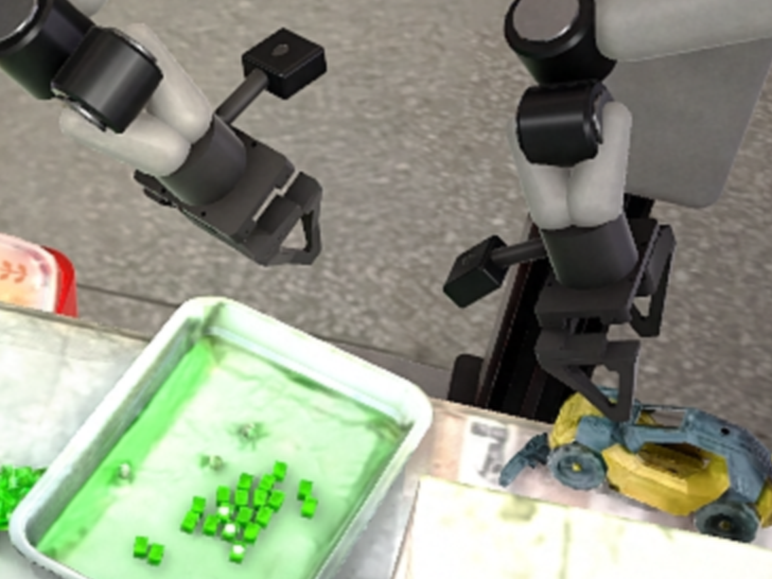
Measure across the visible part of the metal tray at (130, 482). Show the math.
Physical size ≈ 21.1 cm
Opposite edges: (105, 398), (349, 552)
Size in pixels = √((349 - 105)² + (552 - 398)²) = 289 px
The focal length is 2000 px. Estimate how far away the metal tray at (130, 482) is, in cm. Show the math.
Distance from the camera = focal length × physical size / size in pixels = 2000 × 21.1 / 289 = 146.0 cm
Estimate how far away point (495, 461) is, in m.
1.484
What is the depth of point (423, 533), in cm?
107.0
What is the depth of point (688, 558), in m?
1.071
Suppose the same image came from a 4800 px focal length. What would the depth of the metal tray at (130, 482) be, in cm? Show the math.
Distance from the camera = focal length × physical size / size in pixels = 4800 × 21.1 / 289 = 350.4 cm
